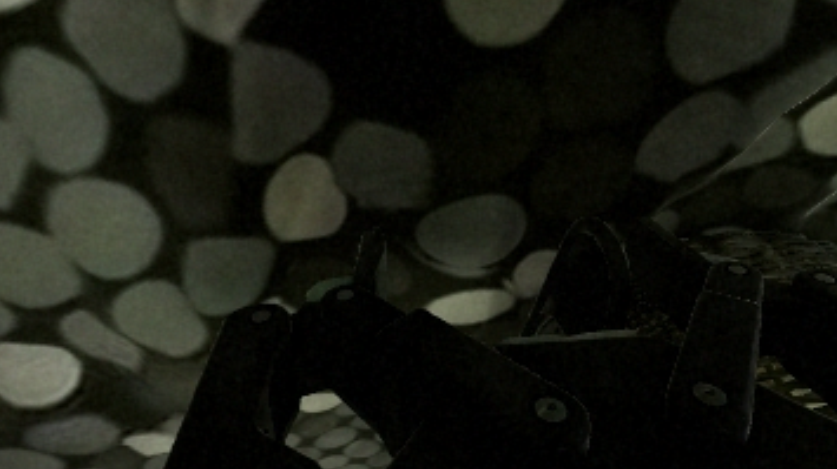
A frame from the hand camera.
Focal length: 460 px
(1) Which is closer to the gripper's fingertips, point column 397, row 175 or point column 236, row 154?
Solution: closer: point column 397, row 175
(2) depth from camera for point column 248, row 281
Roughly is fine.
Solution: 8 inches, roughly.
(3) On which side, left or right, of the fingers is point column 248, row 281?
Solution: My answer: left.
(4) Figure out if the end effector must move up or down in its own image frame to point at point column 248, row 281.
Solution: Move down in the image.
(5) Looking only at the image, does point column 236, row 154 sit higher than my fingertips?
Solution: Yes.
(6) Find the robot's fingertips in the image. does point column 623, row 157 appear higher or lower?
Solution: Point column 623, row 157 is higher in the image.
